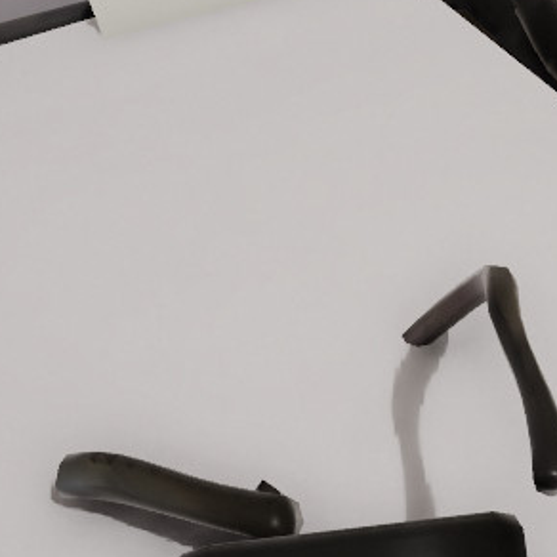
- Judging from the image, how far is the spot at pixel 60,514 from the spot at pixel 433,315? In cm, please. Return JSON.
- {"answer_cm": 6.6}
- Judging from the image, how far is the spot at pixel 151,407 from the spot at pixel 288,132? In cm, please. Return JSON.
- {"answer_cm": 7.4}
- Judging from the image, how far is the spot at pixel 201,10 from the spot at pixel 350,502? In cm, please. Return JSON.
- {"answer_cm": 13.9}
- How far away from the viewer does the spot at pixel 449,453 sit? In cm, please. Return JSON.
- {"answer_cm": 17.6}
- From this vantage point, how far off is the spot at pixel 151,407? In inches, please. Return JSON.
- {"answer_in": 7.3}
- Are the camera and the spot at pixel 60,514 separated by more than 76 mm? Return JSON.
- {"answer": true}
